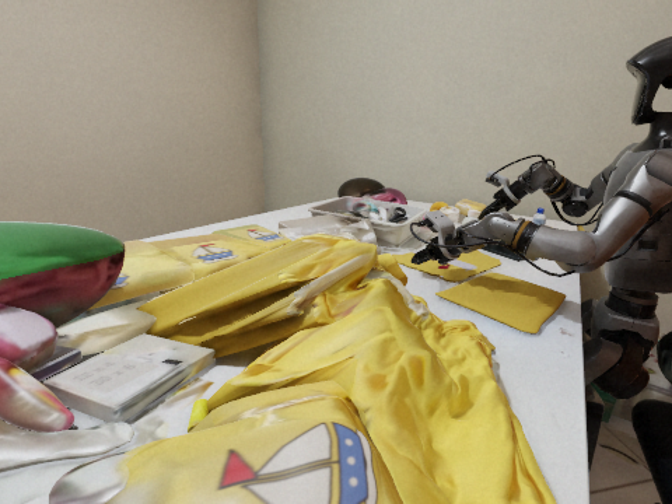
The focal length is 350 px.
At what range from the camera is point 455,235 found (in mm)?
721

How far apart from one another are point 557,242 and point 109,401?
68.5 cm

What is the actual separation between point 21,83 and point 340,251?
158.3 cm

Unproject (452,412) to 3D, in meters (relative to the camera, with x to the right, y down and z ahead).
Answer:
(0.139, 0.189, 0.403)

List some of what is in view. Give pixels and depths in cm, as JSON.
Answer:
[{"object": "flat yellow cloth", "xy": [531, 303], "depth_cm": 67.9}, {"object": "notebook", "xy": [112, 382], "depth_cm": 43.5}]

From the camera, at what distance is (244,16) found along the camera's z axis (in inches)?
83.08

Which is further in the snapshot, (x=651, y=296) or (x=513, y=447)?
(x=651, y=296)

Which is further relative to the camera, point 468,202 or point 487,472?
point 468,202

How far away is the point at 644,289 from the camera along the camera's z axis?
685 millimetres

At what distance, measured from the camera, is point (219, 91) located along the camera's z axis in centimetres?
207.3

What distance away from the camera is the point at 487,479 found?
1.044 ft

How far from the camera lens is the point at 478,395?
42.4 centimetres

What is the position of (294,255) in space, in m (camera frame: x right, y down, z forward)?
(-0.061, 0.006, 0.553)

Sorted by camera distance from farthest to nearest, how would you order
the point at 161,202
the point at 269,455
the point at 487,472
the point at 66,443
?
1. the point at 161,202
2. the point at 66,443
3. the point at 487,472
4. the point at 269,455

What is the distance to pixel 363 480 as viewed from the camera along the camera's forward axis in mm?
279

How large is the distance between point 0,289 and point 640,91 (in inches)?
41.20

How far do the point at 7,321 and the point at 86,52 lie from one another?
1.56 meters

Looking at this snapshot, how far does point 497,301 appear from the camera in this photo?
683 millimetres
